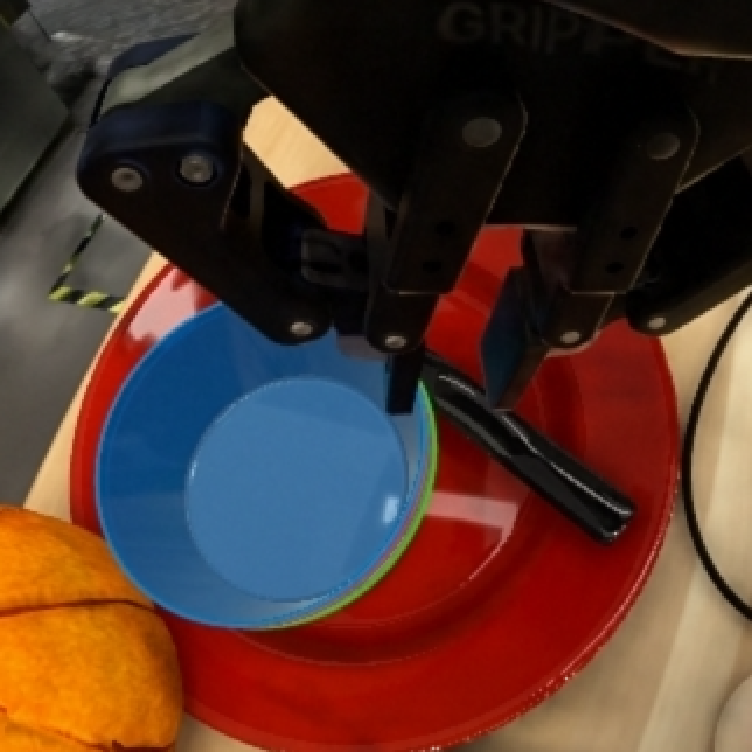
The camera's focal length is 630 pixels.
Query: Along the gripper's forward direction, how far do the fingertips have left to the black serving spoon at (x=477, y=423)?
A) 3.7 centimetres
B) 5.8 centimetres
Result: B)
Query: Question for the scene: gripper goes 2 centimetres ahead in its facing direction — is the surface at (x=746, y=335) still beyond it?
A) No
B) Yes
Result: B)
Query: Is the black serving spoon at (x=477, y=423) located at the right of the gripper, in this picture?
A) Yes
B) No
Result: A)
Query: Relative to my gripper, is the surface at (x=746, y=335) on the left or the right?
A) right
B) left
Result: A)
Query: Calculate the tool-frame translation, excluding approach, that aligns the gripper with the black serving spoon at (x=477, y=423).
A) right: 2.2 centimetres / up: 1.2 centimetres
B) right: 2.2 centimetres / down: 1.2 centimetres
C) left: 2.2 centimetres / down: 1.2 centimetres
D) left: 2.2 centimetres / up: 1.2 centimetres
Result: A)
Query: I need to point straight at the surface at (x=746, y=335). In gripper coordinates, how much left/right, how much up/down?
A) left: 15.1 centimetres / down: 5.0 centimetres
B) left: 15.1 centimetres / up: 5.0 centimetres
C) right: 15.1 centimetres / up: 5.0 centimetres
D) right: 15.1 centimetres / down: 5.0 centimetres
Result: C)
